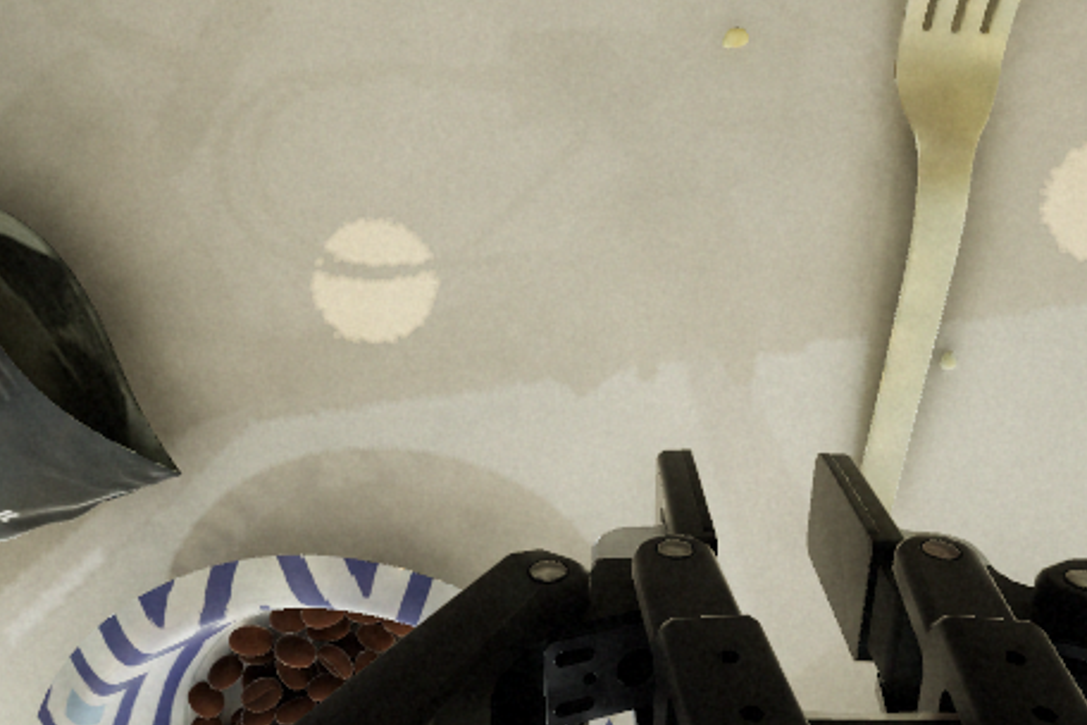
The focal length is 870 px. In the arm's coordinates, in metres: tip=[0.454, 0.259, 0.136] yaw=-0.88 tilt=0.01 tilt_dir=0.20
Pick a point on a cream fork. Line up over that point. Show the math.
Cream fork: at (952, 63)
Spot straight below the gripper: (718, 406)
Error right in the image ≈ 0.046 m
Error up in the image ≈ 0.081 m
Image right, in the arm's axes = (cos(yaw), sin(yaw)) = (cos(-0.88), sin(-0.88)) = (0.637, -0.771)
Image up, in the arm's axes = (-sin(yaw), cos(yaw)) = (0.771, 0.637)
Move = error right × image right + error up × image up = 0.046 × (0.637, -0.771) + 0.081 × (0.771, 0.637) = (0.092, 0.016) m
Target = tip + move = (0.454, 0.259) + (0.092, 0.016) = (0.546, 0.275) m
Distance to move = √(0.092² + 0.016²) = 0.093 m
Lined up already (within 0.02 m)? 0.093 ≥ 0.02, so no
